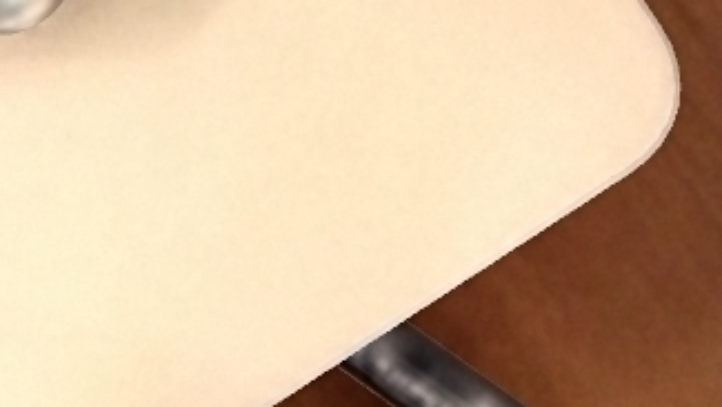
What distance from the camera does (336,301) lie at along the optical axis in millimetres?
177

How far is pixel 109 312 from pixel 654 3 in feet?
0.41

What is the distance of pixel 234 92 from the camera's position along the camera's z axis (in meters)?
0.18

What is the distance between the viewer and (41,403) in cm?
17.7

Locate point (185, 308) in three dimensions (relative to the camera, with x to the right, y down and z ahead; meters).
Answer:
(-0.015, 0.009, 0.177)

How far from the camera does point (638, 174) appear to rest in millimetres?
279

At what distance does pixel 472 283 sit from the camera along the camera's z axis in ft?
0.92

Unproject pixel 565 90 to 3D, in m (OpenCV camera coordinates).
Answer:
(0.017, -0.010, 0.177)

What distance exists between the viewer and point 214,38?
176 mm

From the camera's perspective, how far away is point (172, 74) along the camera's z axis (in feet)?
0.58

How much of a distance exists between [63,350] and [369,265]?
0.090ft

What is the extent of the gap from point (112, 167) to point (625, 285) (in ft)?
0.39

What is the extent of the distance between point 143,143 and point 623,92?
4.1 centimetres

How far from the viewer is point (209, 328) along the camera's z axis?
177 millimetres

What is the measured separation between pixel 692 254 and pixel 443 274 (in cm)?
10.9

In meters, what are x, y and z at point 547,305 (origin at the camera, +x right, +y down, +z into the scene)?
(0.025, 0.014, 0.280)

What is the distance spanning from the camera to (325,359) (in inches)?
7.00
